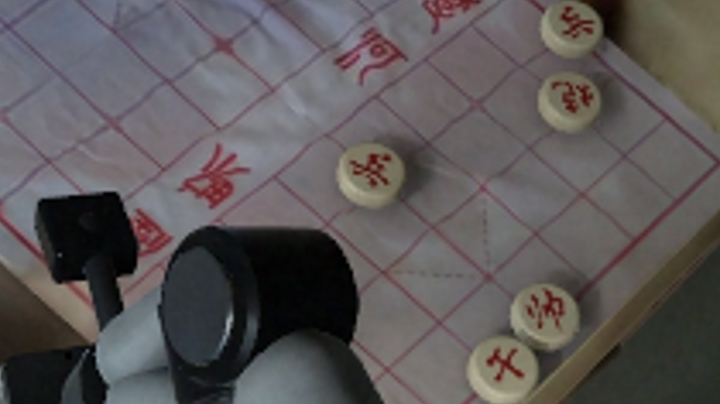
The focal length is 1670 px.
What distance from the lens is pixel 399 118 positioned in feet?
3.826

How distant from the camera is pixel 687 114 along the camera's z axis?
121.4 cm

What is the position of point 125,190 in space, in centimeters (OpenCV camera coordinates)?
(-15.1, -0.7, 109.7)

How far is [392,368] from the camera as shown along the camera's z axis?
106.2 cm

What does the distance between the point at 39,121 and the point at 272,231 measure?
1.554 ft

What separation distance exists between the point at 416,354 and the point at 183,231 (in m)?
0.170

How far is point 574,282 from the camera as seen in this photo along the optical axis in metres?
1.120

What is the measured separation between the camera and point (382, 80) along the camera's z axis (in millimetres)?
1181

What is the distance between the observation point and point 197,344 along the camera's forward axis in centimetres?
66.2

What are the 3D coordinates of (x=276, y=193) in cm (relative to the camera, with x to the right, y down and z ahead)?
(-5.5, -0.5, 111.6)

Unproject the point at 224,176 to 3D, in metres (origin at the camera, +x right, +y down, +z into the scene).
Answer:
(-0.089, -0.017, 1.116)

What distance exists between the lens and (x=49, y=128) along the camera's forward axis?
1112 millimetres

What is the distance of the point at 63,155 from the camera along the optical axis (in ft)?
3.618

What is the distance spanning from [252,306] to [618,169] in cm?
58.1

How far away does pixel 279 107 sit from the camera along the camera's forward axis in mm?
1153
